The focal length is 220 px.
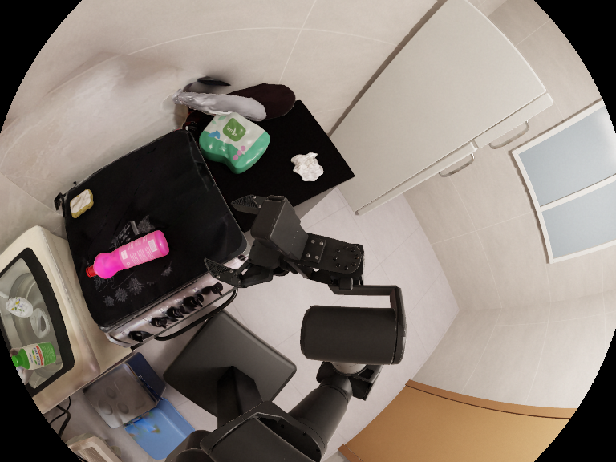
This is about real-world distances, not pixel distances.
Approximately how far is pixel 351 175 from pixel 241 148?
501mm

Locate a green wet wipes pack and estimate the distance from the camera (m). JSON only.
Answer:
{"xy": [230, 134], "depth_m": 0.686}

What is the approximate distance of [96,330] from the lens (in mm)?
487

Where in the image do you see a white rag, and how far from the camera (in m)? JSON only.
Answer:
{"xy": [306, 171], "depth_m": 0.853}

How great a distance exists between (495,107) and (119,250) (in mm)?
1475

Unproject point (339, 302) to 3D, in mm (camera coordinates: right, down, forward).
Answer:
(238, 540, 1605)

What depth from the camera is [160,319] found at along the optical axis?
0.509 m

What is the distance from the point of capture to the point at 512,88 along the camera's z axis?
0.522m

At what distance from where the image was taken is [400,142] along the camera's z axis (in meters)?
1.179

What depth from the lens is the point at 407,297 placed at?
1859 mm

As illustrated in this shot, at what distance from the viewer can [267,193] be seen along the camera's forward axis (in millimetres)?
793

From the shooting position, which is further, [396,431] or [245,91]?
[396,431]

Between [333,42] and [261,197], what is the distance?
31.72 inches

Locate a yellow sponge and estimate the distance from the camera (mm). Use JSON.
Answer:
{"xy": [78, 201], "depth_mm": 417}

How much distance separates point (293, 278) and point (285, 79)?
122.1cm

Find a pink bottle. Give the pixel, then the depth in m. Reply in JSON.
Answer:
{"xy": [135, 256], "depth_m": 0.438}

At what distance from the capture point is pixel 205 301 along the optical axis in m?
0.606

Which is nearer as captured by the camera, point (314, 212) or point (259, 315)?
point (259, 315)

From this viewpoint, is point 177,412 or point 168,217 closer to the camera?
point 168,217

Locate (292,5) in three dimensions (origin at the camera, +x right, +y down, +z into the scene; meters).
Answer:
(-0.048, -0.692, 0.429)

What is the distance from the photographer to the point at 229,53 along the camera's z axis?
0.519 metres
